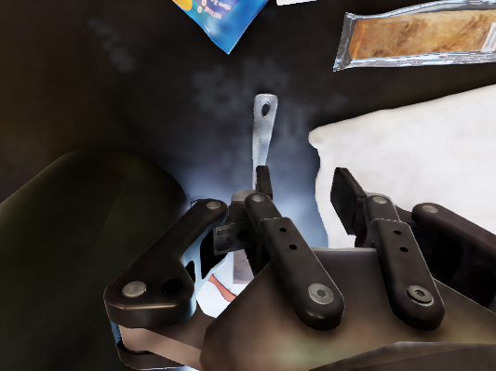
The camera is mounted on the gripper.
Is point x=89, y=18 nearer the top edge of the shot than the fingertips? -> yes
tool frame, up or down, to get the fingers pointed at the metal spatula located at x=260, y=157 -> down
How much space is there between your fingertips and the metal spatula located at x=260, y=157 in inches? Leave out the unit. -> 5.6
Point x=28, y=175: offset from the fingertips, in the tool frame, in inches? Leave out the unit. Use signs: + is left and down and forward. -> 11.0, 2.6, 6.1
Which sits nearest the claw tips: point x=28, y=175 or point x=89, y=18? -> point x=89, y=18
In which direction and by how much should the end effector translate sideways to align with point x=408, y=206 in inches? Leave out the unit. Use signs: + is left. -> -6.4
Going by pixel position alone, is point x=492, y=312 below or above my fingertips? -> below
